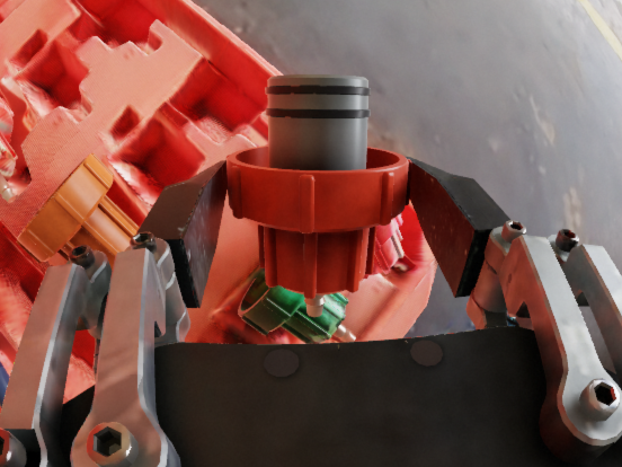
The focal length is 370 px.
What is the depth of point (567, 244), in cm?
6.2
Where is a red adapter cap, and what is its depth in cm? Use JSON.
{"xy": [293, 190], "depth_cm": 9.6}
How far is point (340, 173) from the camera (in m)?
0.095
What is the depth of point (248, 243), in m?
0.209
